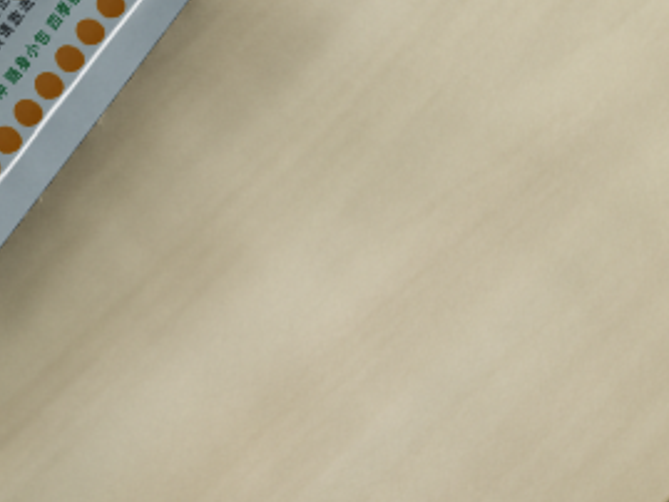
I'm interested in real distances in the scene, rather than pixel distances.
<question>How far is the point at [108, 120] located from the point at [346, 408]?</question>
<answer>I'd say 6.2 cm.</answer>
<question>Distance of the point at [108, 120] from camera < 60 cm? Answer yes or no.</question>
<answer>no</answer>
<question>Between the point at [48, 192] and the point at [538, 416], how far is it?</question>
<answer>Approximately 8.5 cm.</answer>
<question>Along the viewing direction, how far away is the point at [75, 366]?</question>
<answer>90.4 cm from the camera.</answer>
<question>What's the depth of the point at [309, 443] in this frame?</question>
<answer>I'd say 90.0 cm.</answer>
